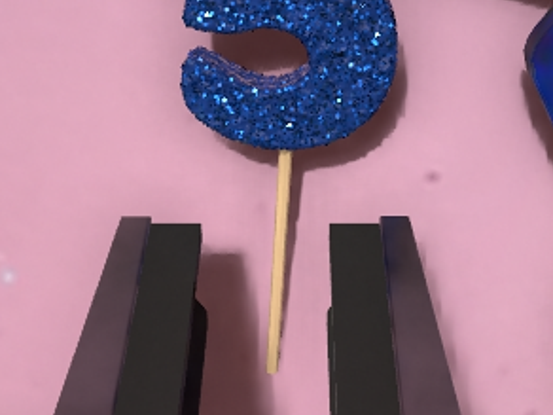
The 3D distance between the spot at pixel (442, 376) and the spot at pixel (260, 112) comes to 5.7 centimetres.
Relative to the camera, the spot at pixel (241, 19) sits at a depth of 15.8 centimetres.
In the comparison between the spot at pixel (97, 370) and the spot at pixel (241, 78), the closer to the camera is the spot at pixel (97, 370).
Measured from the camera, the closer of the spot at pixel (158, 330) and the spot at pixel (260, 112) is the spot at pixel (158, 330).
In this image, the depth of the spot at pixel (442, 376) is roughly 12.5 centimetres.
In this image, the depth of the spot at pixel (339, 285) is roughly 14.1 centimetres.
